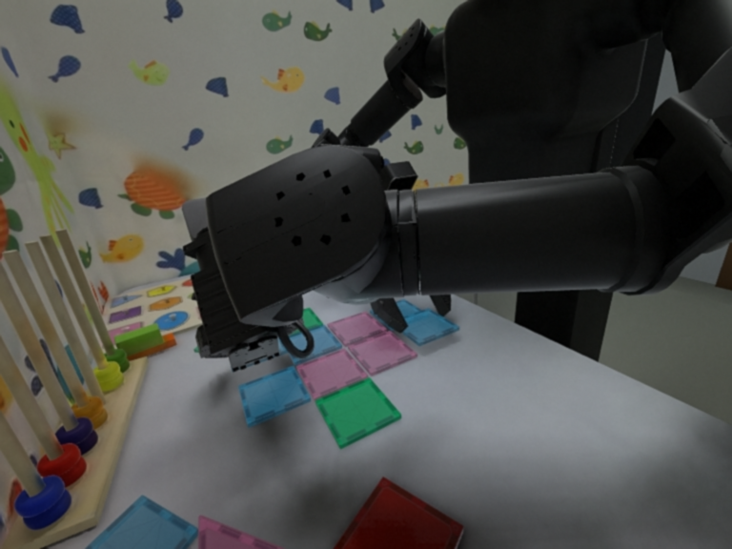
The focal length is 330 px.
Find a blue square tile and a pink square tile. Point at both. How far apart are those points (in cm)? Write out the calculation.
Blue square tile: pixel (436, 327), depth ≈ 48.7 cm
Pink square tile: pixel (354, 329), depth ≈ 53.3 cm
Difference across the image ≈ 12.5 cm
Depth difference = 53.3 - 48.7 = 4.6 cm
Distance = √(difference across the image² + depth difference²) = √(12.5² + 4.6²) = 13.3 cm
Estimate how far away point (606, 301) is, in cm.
79.8
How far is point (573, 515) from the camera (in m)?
0.256
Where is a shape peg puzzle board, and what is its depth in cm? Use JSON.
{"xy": [149, 318], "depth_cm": 63.2}
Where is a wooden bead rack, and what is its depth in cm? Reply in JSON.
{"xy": [88, 498], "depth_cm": 29.3}
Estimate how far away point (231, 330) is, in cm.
21.8
